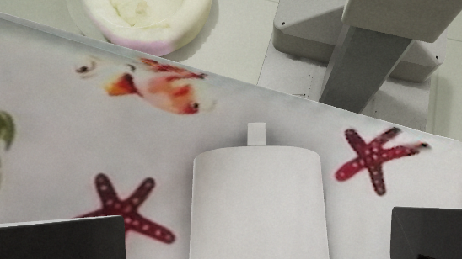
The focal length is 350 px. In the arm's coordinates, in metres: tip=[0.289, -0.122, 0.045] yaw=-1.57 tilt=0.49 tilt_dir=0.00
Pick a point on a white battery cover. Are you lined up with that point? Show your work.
White battery cover: pixel (248, 202)
Spot straight below the gripper: (257, 239)
Error right in the picture ~ -0.003 m
Error up in the picture ~ 0.011 m
Picture right, in the arm's axes = (cos(yaw), sin(yaw)) = (cos(-1.57), sin(-1.57)) = (0.001, -1.000)
Picture up, in the arm's axes = (-sin(yaw), cos(yaw)) = (1.000, 0.001)
Move = error right * picture right + error up * picture up = -0.003 * (0.001, -1.000) + 0.011 * (1.000, 0.001) = (0.011, 0.003) m
New position = tip + move = (0.289, -0.122) + (0.011, 0.003) = (0.300, -0.119) m
Distance to move = sqrt(0.011**2 + 0.003**2) = 0.011 m
Lined up (within 0.02 m)? 0.011 < 0.02, so yes
